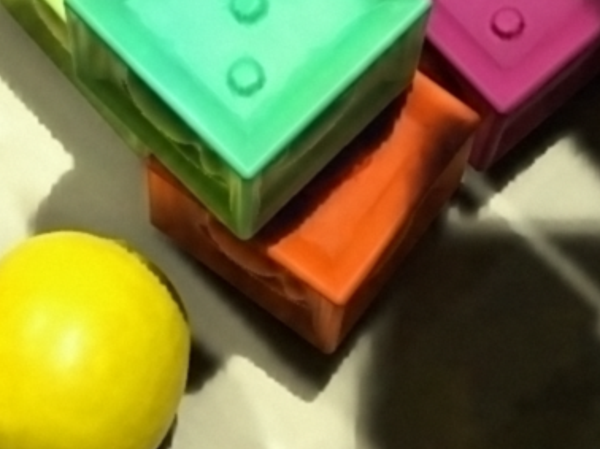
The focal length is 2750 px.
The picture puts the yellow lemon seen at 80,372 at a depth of twenty-three inches.
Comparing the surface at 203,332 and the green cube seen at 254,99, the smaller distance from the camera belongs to the green cube seen at 254,99.
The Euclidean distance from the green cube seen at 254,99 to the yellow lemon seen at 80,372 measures three inches.
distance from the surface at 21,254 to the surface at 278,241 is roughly two inches
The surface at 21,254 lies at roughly twenty-four inches from the camera.
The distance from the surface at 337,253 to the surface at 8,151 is four inches.
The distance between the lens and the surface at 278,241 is twenty-three inches.
